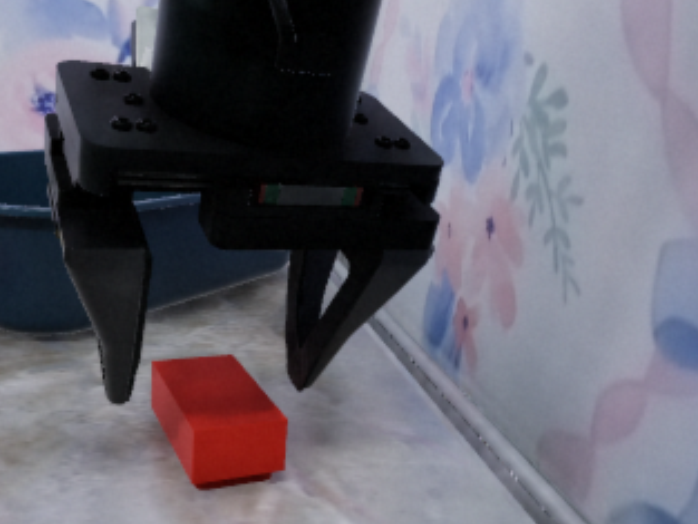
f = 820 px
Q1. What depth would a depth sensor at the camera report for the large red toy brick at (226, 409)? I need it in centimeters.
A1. 28.3 cm

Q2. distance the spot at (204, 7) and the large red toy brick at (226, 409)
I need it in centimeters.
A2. 13.6 cm

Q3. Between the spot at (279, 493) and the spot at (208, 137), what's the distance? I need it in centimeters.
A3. 12.5 cm

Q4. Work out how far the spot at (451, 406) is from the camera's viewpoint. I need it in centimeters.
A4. 39.9 cm

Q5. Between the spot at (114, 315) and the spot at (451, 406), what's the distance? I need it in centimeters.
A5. 20.9 cm

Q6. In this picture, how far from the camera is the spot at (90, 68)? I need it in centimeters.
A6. 24.9 cm

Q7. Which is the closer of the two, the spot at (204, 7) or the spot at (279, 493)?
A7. The spot at (204, 7)

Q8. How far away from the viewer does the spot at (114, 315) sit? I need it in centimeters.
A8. 23.4 cm

